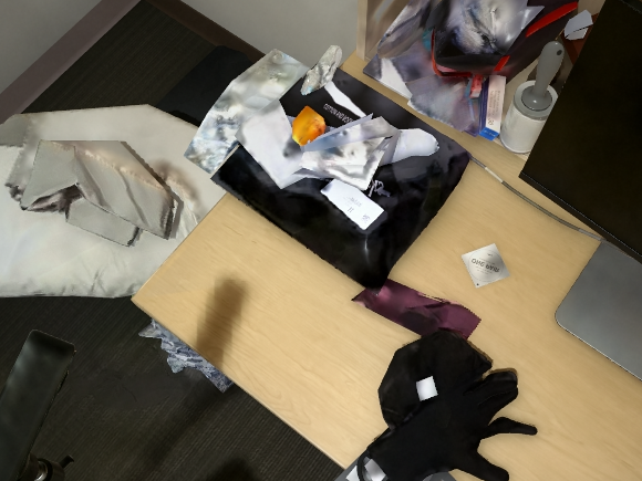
The black glove at column 442, row 403 sits 96.0 centimeters from the camera.
Measured point to point, the black glove at column 442, row 403 and pixel column 549, row 63 are 48.6 centimeters apart.
Between pixel column 549, row 63 and pixel column 565, row 40, the nearer to the camera turns out to be pixel column 549, row 63.
The camera sees pixel column 629, row 425 at a depth of 99.6 centimeters.
From the camera's viewpoint, the closer of pixel column 84, row 442 and pixel column 568, row 288 is pixel column 568, row 288.
